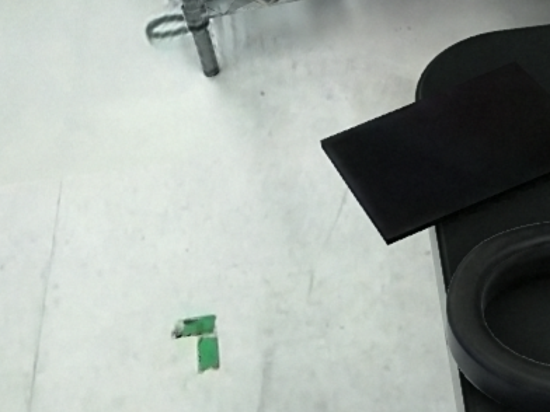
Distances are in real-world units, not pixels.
The distance of pixel x=472, y=309 from pixel x=502, y=69 is about 0.058 m.
The distance of pixel x=473, y=52 from pixel x=428, y=136 is about 0.026 m.
The distance of pixel x=428, y=154 from pixel x=479, y=210 is about 0.013 m.
As for pixel x=472, y=309 and pixel x=502, y=69, the farther away is pixel x=502, y=69.
The distance between the camera and pixel x=517, y=324 comes out to 0.123 m.
From the viewpoint of this photo, pixel x=473, y=52 is 0.160 m away.
